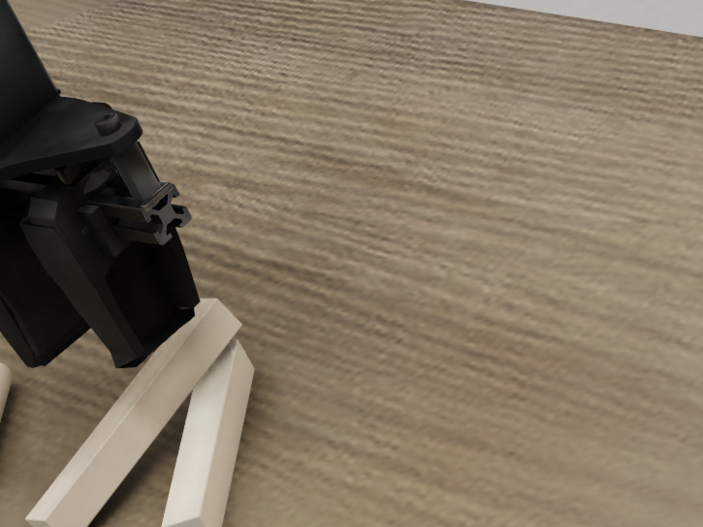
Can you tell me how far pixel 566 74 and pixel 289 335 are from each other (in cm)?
10.7

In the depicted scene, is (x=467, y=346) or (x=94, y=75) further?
(x=94, y=75)

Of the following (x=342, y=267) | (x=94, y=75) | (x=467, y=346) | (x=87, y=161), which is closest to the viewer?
(x=87, y=161)

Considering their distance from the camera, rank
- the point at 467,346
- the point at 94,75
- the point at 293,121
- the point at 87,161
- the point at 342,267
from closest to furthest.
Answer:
the point at 87,161
the point at 467,346
the point at 342,267
the point at 293,121
the point at 94,75

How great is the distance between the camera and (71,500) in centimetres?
81.5

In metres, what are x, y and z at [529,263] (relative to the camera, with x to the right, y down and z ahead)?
(0.042, 0.000, 0.833)

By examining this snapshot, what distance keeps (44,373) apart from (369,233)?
9.1 centimetres

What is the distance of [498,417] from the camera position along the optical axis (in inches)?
30.92

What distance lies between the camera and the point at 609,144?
863mm

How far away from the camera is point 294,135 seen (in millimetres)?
941

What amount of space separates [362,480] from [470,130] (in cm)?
14.2

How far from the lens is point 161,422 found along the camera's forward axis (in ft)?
2.717

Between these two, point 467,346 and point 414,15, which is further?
point 414,15

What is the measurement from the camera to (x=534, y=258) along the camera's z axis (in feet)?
2.738

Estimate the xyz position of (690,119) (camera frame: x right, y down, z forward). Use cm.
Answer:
(8.2, -3.5, 85.6)

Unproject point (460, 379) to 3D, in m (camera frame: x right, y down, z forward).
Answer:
(0.025, 0.026, 0.805)

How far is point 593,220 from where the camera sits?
0.837 metres

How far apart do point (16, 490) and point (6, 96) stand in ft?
0.374

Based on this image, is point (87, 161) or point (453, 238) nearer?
point (87, 161)

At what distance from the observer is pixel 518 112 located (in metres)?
0.897

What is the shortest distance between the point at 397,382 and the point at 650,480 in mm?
94

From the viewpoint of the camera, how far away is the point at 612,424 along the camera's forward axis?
0.763 meters

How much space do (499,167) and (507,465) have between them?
12.9 centimetres
